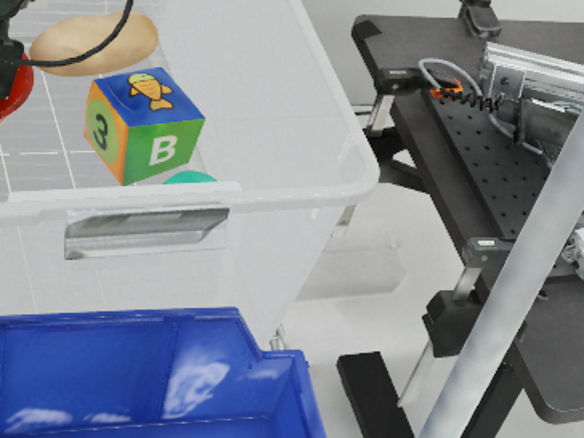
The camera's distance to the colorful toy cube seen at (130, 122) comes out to 1.2 m.
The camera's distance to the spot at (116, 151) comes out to 1.2 m.
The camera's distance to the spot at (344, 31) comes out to 2.4 m.
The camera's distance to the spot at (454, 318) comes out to 1.2 m.
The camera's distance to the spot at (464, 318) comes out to 1.2 m.
